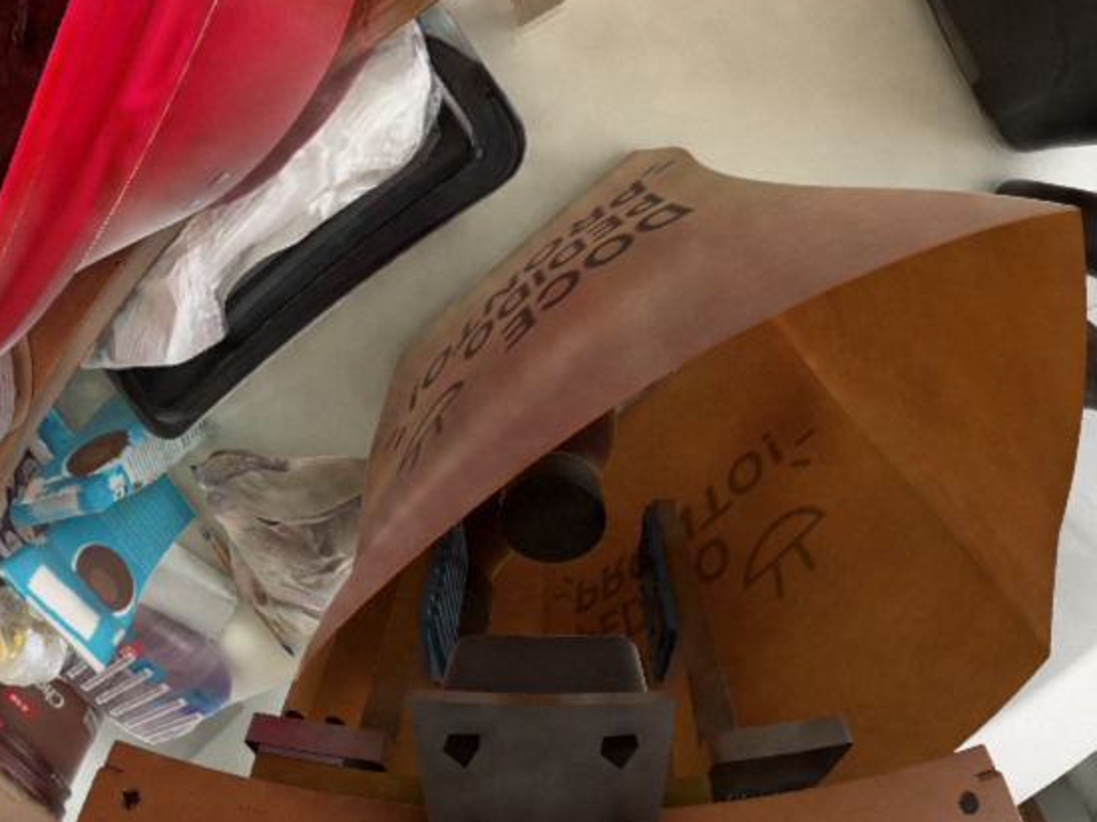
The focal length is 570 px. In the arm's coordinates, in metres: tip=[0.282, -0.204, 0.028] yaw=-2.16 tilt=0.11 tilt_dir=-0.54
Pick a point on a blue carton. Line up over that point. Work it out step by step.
Blue carton: at (102, 570)
Where the gripper would land: (550, 515)
Error right in the image ≈ -0.306 m
Error up in the image ≈ -0.125 m
Image right, in the arm's axes = (cos(yaw), sin(yaw)) = (cos(-2.16), sin(-2.16)) = (-0.556, -0.831)
Image up, in the arm's axes = (-sin(yaw), cos(yaw)) = (0.831, -0.556)
Move = error right · image right + error up · image up = -0.306 · (-0.556, -0.831) + (-0.125) · (0.831, -0.556) = (0.066, 0.324) m
Target = tip + move = (0.282, -0.204) + (0.066, 0.324) = (0.348, 0.120) m
Distance to move = √(0.066² + 0.324²) = 0.331 m
Lined up before moving (within 0.02 m)? 0.331 ≥ 0.02, so no
